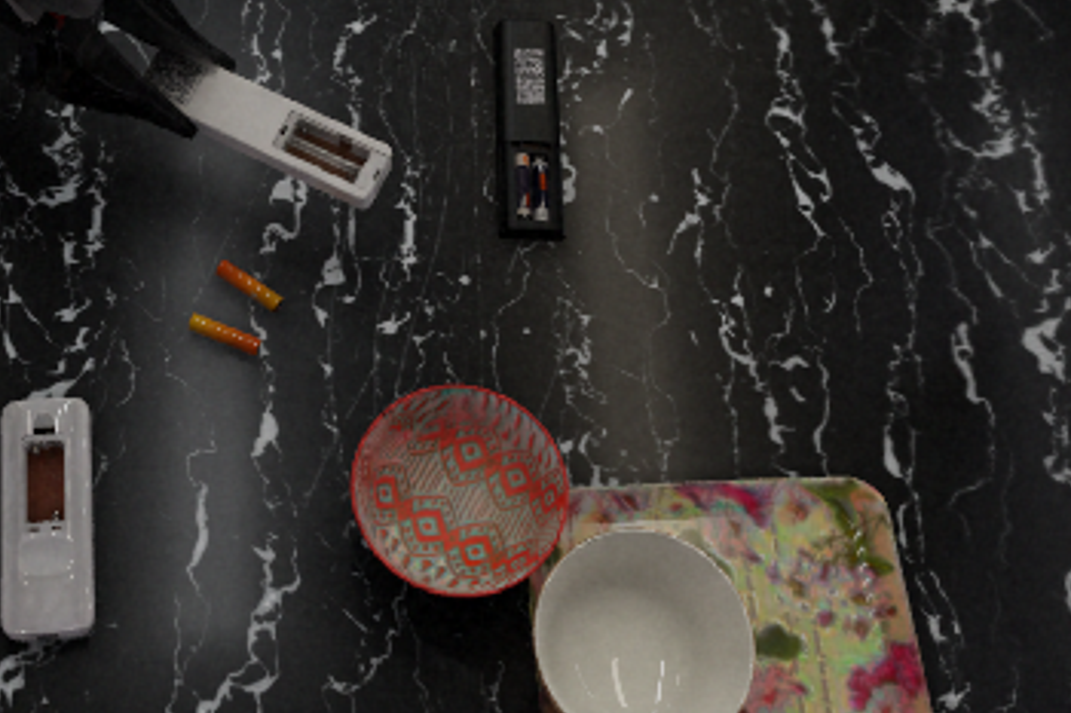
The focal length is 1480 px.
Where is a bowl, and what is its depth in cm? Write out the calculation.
Pixel: (680, 677)
Edge pixels: (533, 642), (755, 642)
Span in the image = 755 - 533 = 222 px
Physical span ≈ 11.4 cm
Depth = focal length * physical span / span in the image = 1480 * 11.4 / 222 = 76.0 cm
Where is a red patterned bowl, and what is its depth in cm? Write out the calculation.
Pixel: (436, 451)
Edge pixels: (351, 491), (569, 491)
Span in the image = 569 - 351 = 218 px
Physical span ≈ 11.7 cm
Depth = focal length * physical span / span in the image = 1480 * 11.7 / 218 = 79.4 cm
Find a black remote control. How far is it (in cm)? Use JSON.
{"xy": [512, 44], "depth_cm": 95.4}
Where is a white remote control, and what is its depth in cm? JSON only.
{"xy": [319, 139], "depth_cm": 83.9}
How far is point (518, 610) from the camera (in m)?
0.83
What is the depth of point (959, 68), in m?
0.99
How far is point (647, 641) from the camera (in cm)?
81.2
